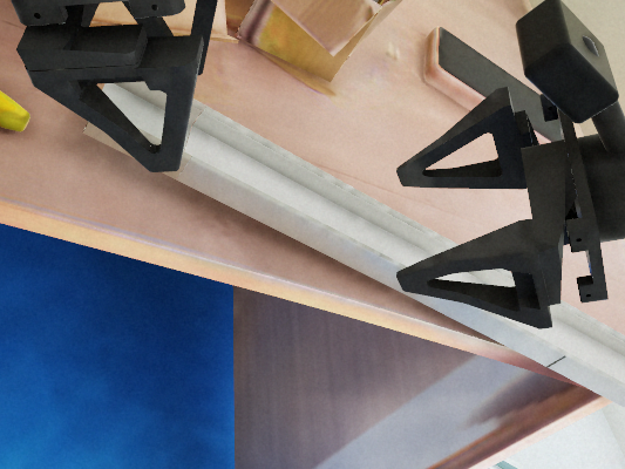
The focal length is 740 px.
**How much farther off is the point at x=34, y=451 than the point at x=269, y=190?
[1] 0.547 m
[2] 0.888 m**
[1]

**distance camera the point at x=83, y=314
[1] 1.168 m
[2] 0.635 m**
[1]

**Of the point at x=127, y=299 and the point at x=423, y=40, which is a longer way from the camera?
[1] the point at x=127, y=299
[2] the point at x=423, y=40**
[1]

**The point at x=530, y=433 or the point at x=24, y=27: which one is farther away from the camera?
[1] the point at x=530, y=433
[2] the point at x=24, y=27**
[1]

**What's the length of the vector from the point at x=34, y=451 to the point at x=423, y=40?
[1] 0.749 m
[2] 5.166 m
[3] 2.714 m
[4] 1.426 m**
[1]

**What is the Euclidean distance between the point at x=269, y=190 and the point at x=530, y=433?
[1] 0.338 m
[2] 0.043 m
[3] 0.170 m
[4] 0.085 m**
[1]

